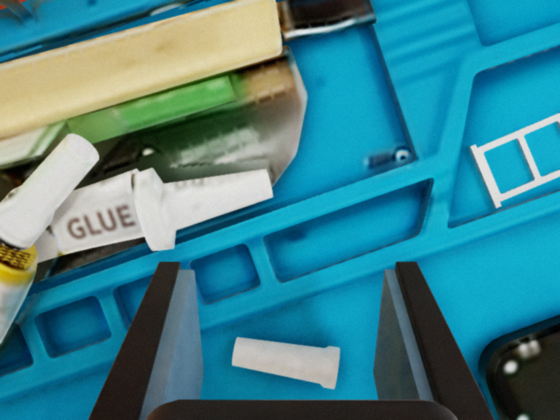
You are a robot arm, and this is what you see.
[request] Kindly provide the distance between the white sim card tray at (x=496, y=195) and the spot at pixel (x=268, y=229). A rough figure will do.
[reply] 6 centimeters
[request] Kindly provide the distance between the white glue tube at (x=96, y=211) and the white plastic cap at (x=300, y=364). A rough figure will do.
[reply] 6 centimeters
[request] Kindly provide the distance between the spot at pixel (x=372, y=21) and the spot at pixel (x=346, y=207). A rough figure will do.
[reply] 4 centimeters
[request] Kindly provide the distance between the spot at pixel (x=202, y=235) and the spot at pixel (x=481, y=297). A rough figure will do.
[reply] 7 centimeters
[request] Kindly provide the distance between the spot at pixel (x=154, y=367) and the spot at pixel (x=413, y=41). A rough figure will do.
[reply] 10 centimeters
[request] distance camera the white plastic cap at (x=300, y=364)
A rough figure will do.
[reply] 13 centimeters
